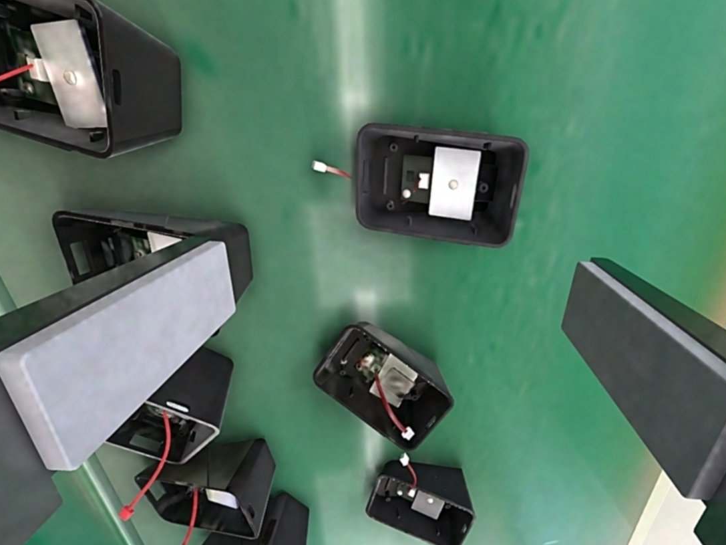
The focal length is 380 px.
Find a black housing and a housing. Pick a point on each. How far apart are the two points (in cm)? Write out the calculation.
Black housing: pixel (111, 98), depth: about 10.6 cm
Housing: pixel (443, 492), depth: about 23.6 cm
Gap in the image plane: about 20.2 cm
Depth gap = 23.6 - 10.6 = 13.0 cm
Total distance = sqrt(gap in the image plane^2 + depth gap^2) = sqrt(20.2^2 + 13.0^2) = 24.0 cm
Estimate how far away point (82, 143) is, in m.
0.116
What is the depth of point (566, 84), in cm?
16.6
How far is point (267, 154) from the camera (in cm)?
15.6
